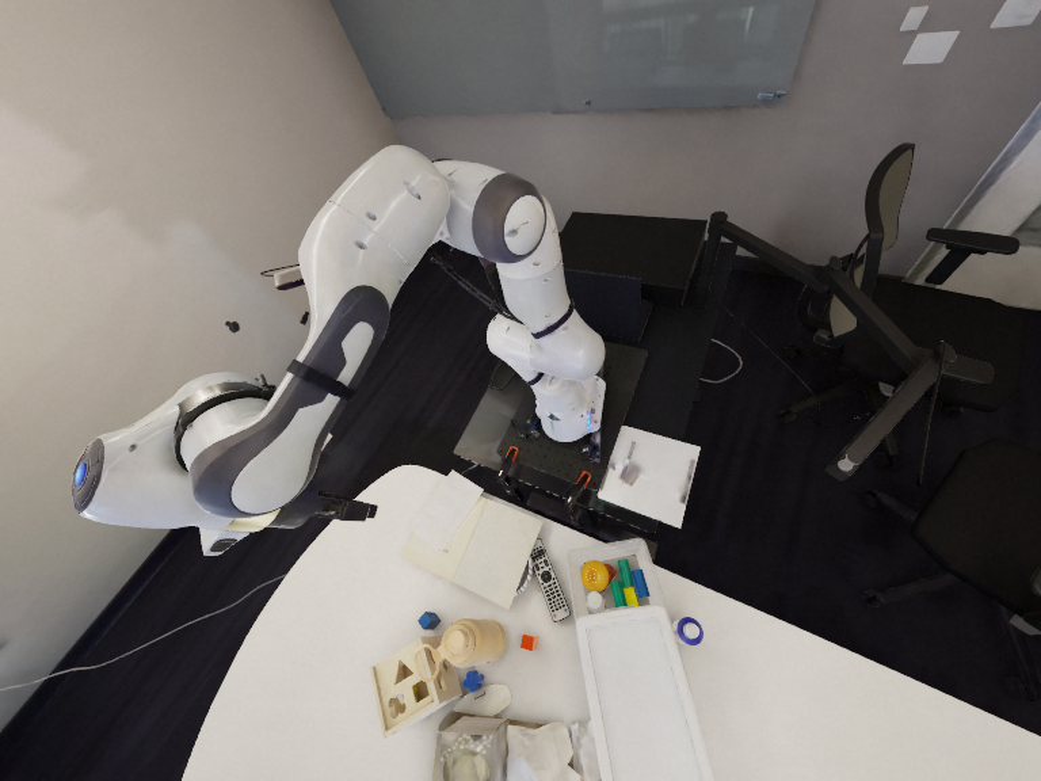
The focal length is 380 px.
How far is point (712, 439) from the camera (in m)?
1.860
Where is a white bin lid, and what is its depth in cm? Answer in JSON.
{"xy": [626, 726], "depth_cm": 75.7}
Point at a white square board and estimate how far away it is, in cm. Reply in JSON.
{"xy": [643, 467], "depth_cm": 97.6}
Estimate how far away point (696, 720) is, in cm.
73.1
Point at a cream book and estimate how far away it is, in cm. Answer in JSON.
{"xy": [494, 533], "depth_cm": 109.0}
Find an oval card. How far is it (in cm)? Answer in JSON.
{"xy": [488, 700], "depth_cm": 92.7}
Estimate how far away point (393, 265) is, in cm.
41.5
